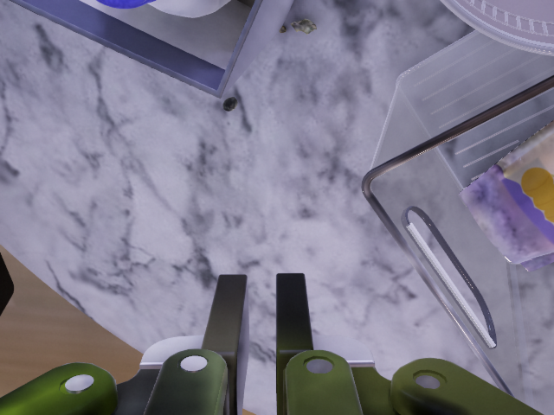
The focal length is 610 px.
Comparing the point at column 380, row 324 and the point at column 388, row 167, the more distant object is the point at column 380, row 324.
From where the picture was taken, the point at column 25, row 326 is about 170 cm away.
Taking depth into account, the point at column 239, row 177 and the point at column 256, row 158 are 2 cm apart.
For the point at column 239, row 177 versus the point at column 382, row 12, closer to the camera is the point at column 382, row 12.
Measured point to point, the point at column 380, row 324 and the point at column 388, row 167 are 23 cm apart.
